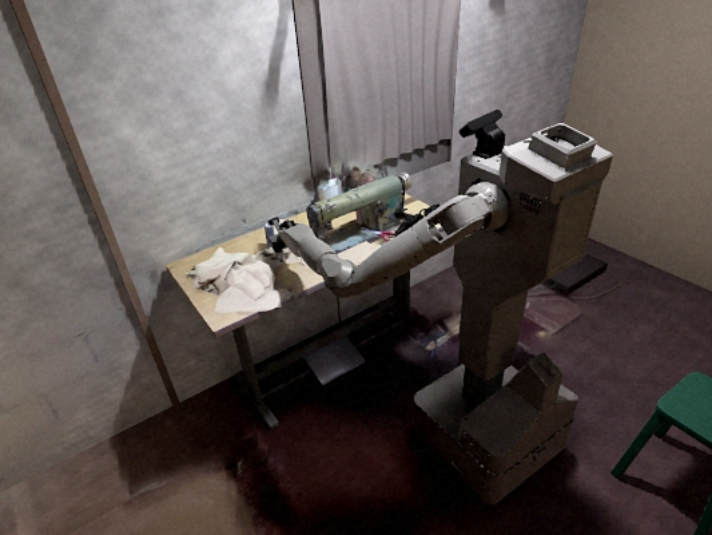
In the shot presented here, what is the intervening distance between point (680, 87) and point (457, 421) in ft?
7.429

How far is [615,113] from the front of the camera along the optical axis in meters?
3.153

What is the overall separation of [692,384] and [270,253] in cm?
175.3

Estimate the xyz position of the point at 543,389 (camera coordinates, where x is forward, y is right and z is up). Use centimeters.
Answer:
(177.3, 66.2, -43.4)

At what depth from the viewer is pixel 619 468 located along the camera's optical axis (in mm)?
2090

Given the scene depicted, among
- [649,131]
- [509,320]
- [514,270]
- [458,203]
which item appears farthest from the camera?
[649,131]

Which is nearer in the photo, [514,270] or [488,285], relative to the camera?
[514,270]

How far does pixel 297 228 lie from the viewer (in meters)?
1.883

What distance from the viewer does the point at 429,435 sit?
85.84 inches

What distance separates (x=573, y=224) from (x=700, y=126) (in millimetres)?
1963

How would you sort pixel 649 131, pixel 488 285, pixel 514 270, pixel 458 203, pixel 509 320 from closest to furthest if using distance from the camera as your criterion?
pixel 458 203 < pixel 514 270 < pixel 488 285 < pixel 509 320 < pixel 649 131

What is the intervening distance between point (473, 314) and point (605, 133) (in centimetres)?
209.8

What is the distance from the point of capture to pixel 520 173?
1.382 metres

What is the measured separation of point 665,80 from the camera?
2.854 meters

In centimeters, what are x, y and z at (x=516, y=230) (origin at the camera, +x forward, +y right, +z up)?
(153.2, 49.1, 11.3)

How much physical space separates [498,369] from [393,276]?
0.740 m

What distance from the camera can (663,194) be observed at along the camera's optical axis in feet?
10.180

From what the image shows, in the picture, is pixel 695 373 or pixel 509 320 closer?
pixel 509 320

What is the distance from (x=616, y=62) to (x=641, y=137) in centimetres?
47.7

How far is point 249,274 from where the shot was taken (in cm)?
193.7

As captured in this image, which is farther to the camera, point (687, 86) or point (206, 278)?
point (687, 86)

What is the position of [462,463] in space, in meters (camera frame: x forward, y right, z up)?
(2.026, 0.435, -0.798)

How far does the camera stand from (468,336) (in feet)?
6.366
